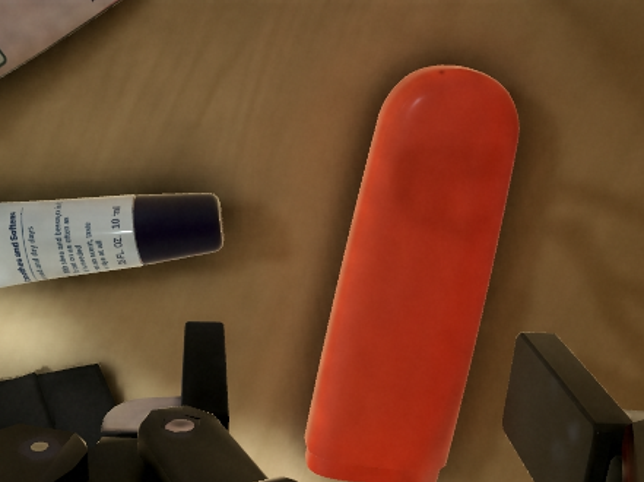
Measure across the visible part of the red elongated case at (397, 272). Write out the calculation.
Real size ≈ 3.9 cm
Edge pixels: (343, 260), (486, 292)
Size in the image = sqrt((486 - 343)^2 + (292 - 260)^2) = 147 px
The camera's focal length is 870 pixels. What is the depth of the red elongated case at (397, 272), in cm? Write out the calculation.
Distance from the camera = focal length * real size / size in the image = 870 * 3.9 / 147 = 23.1 cm
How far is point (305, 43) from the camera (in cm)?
22.2
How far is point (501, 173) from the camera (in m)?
0.22
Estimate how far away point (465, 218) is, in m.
0.22
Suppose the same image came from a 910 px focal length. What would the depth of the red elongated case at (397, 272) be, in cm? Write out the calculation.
Distance from the camera = focal length * real size / size in the image = 910 * 3.9 / 147 = 24.1 cm
